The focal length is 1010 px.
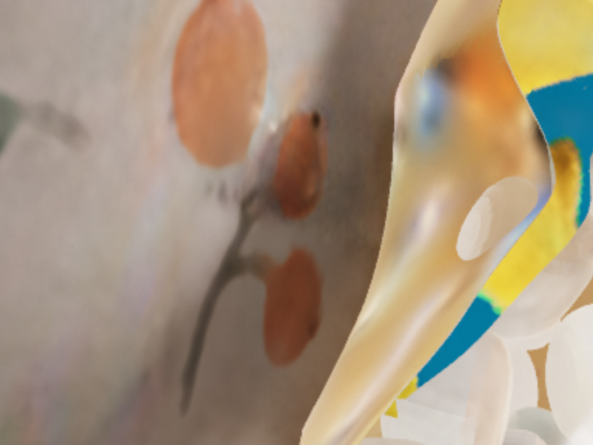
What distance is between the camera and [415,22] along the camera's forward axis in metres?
0.232

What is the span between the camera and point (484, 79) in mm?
178

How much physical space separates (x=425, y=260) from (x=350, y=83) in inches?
1.75

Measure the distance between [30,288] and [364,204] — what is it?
9.7cm

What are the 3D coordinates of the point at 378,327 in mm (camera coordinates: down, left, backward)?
(19, -15, -180)

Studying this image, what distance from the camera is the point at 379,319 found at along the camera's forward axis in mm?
183

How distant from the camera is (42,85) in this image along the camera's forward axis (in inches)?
5.30

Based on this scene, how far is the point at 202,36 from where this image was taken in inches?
6.42

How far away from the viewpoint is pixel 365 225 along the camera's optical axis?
0.720ft

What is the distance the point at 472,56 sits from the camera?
0.179 m

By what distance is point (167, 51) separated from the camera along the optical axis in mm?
156

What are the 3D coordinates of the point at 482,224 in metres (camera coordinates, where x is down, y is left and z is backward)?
(0.000, -0.031, -0.167)

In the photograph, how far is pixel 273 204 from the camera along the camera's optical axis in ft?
0.610

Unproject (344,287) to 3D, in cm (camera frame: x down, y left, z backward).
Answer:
(1.4, -1.0, -21.3)
